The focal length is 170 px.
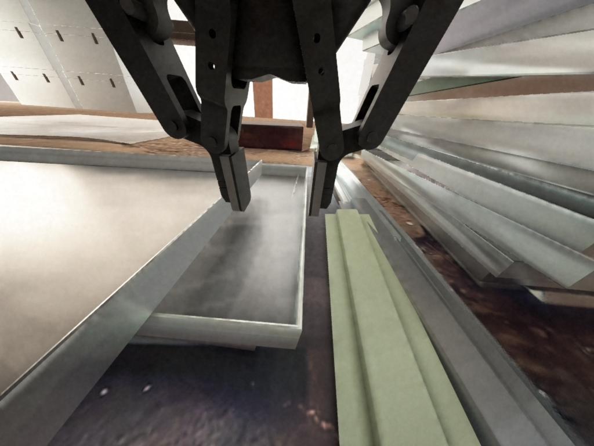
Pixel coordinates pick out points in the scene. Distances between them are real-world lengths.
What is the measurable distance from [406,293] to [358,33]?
0.536m

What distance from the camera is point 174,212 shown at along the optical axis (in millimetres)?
196

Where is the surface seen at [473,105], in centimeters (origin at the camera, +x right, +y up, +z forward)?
(27.4, 18.2, 26.7)

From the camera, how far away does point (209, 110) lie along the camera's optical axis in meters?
0.080

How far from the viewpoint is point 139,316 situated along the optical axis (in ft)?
0.284

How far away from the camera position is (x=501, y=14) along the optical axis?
228 mm

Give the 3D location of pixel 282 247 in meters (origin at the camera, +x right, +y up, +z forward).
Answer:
(-0.017, -0.028, 0.198)

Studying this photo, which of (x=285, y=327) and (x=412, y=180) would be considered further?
(x=412, y=180)

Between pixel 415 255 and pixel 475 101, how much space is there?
0.832 feet

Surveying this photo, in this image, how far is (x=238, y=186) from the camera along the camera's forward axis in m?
0.104

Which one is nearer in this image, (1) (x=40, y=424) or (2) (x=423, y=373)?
(1) (x=40, y=424)

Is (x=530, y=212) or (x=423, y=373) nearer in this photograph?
(x=423, y=373)

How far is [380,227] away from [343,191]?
0.613 feet

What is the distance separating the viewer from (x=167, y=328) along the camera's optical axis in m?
0.103

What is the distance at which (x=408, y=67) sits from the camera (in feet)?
0.220

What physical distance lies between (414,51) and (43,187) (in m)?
0.436

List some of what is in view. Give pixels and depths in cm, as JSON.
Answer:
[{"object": "pale green strip", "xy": [403, 378], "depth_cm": 12.0}, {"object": "silver strip", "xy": [348, 188], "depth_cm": 44.9}]

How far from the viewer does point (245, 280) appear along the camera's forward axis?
0.506ft
